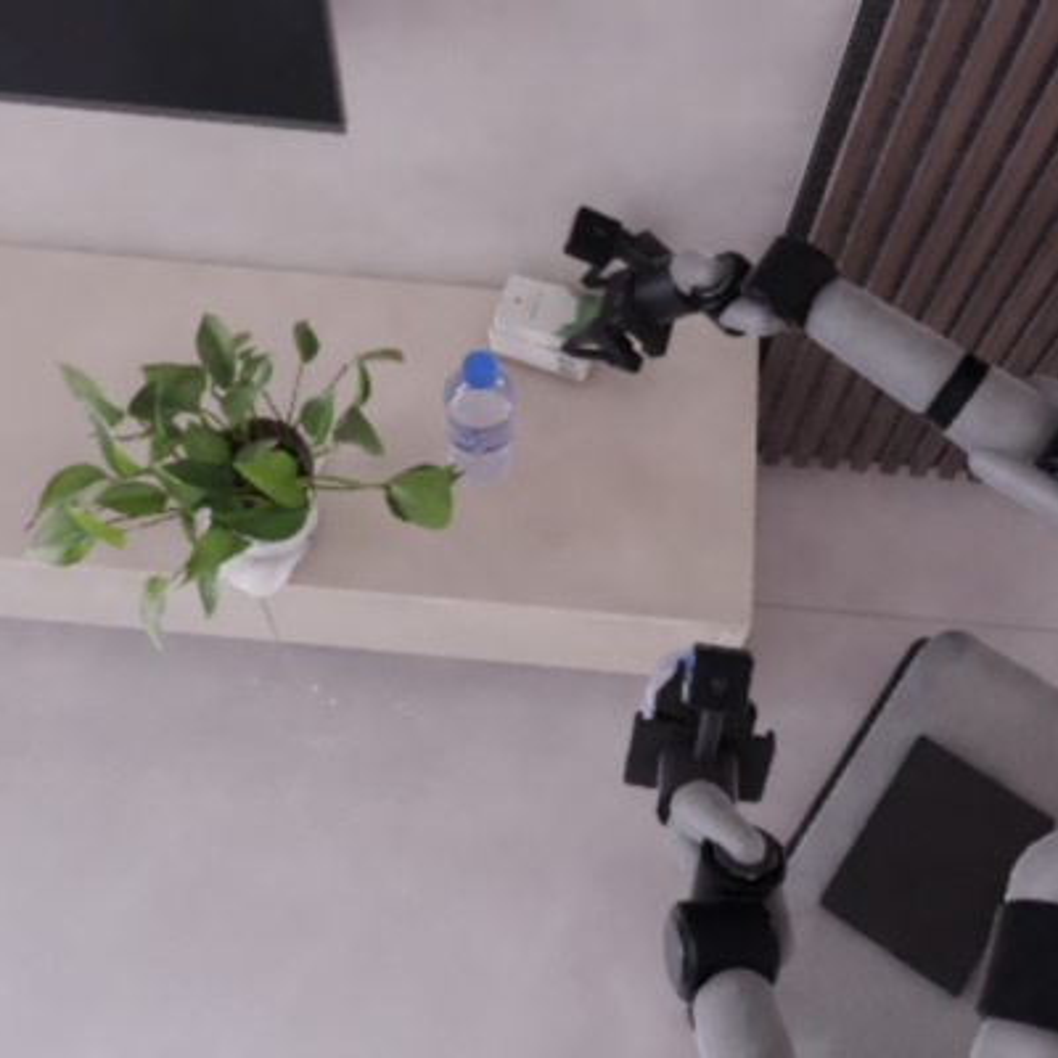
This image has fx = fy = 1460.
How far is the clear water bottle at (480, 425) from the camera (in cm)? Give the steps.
True size ≈ 6.6 cm
Edge pixels: (442, 425), (515, 425)
Apparent size = 515 - 442 = 73 px
Distance = focal length × true size / apparent size = 1460 × 6.6 / 73 = 132.0 cm
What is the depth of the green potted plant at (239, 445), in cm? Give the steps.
True size ≈ 30.6 cm
Edge pixels: (34, 534), (370, 390)
Apparent size = √((370 - 34)² + (534 - 390)²) = 366 px
Distance = focal length × true size / apparent size = 1460 × 30.6 / 366 = 122.1 cm
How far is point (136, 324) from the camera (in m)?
1.478
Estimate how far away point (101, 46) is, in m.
1.067
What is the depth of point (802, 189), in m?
1.303
